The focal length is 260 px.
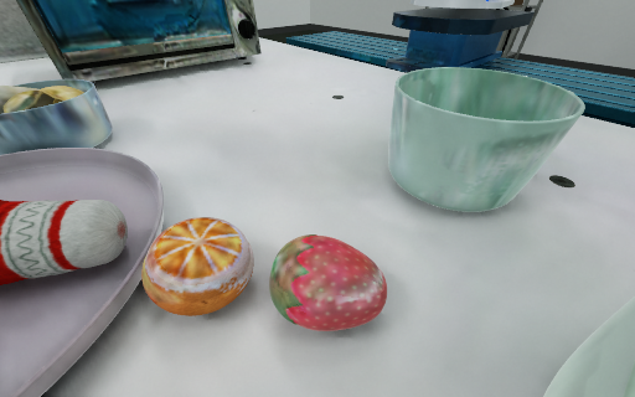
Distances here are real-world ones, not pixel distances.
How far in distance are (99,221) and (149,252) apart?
0.142 ft

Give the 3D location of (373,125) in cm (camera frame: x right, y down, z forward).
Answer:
(7.4, -9.5, 33.7)

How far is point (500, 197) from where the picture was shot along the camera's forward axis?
0.631 ft

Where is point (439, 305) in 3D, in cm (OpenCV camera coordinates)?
(7.1, 6.3, 15.0)

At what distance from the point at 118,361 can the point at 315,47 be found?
2.827 ft

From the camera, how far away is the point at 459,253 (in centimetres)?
17.8

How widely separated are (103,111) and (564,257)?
46.1cm

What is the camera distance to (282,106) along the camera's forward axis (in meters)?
0.39

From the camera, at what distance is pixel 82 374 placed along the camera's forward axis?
125 millimetres

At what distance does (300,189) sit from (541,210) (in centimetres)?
20.2

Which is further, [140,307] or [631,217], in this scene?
[631,217]

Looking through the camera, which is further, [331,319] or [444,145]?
[444,145]

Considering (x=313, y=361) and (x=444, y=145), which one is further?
(x=444, y=145)

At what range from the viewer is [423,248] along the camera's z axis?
182 millimetres

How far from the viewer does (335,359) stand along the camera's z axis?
0.424 ft

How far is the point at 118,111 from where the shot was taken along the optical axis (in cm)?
38.2

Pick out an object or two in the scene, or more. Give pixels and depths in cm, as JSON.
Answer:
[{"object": "green cup", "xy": [439, 120], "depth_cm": 16.7}, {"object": "red ketchup bottle", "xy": [94, 231], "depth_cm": 14.4}, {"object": "pink red strawberry", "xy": [318, 279], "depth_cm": 11.6}]

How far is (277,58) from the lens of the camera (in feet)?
2.08
